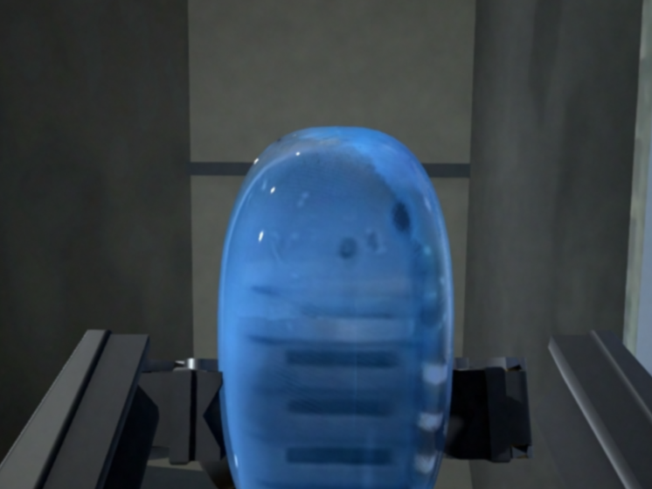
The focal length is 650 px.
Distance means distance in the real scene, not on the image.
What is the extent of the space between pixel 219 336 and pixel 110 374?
0.164ft

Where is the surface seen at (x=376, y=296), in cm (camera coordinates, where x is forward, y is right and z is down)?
(14.7, 1.1, 1.2)

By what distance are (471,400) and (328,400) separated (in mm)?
38

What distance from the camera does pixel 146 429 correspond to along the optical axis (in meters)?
0.127

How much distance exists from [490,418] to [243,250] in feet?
0.242

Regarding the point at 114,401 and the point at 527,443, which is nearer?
the point at 114,401

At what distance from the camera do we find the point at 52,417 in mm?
104

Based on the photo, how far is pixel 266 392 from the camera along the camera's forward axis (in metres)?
0.149

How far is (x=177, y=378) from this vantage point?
0.526 feet

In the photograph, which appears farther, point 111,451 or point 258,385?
point 258,385

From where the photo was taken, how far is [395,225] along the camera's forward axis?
145 mm

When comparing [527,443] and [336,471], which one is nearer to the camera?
[336,471]

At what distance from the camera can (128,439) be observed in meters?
0.121

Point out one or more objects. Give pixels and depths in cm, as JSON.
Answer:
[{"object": "blue soap dish", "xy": [364, 457], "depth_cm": 15.2}]

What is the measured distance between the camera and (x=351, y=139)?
0.152 m

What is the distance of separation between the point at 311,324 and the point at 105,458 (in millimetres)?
60

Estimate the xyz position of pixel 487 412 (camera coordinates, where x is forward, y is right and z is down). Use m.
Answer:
(0.163, 0.040, 0.042)

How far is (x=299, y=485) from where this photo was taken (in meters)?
0.153
